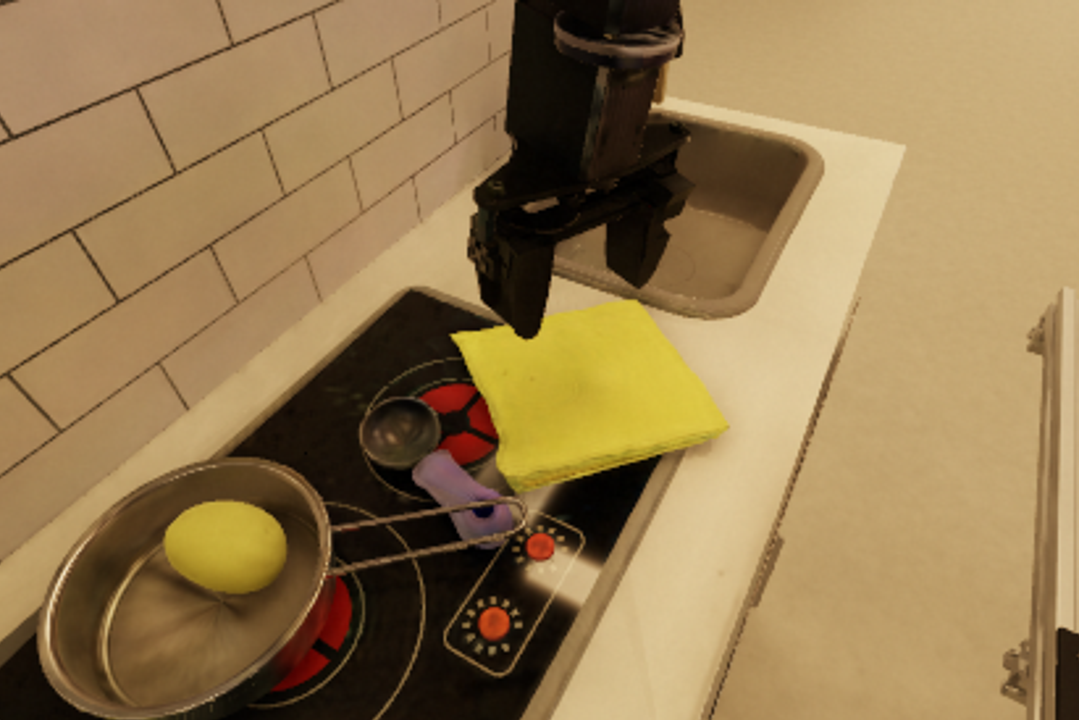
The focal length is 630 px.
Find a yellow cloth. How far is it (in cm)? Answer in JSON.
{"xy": [555, 382], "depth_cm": 32.0}
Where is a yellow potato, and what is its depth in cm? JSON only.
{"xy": [248, 542], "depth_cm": 23.3}
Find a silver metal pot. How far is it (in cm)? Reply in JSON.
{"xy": [166, 631], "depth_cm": 24.1}
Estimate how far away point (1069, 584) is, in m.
0.260
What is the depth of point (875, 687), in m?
0.858
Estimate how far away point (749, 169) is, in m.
0.526
